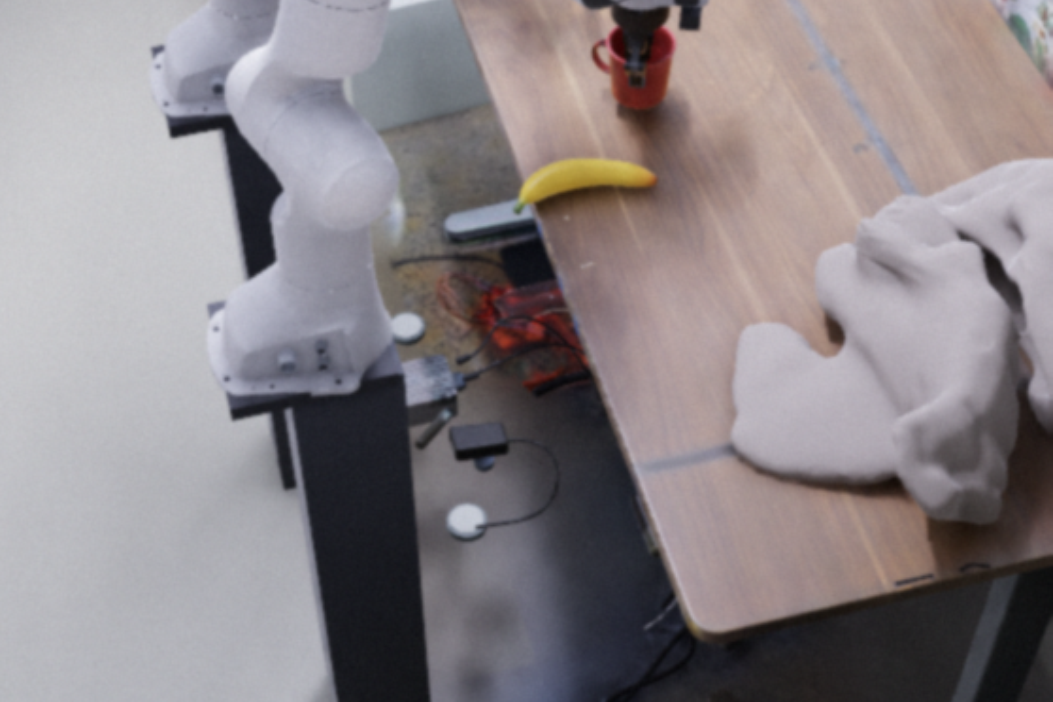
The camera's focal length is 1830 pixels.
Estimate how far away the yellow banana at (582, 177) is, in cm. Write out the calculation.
Physical size: about 16.0 cm
Edges: (520, 191), (639, 166)
Size in pixels = sqrt((639 - 520)^2 + (191 - 166)^2) = 122 px
Depth = focal length * physical size / size in pixels = 1830 * 16.0 / 122 = 240.0 cm
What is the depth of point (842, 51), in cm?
255.8
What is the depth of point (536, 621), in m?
2.963
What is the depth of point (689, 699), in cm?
286.1
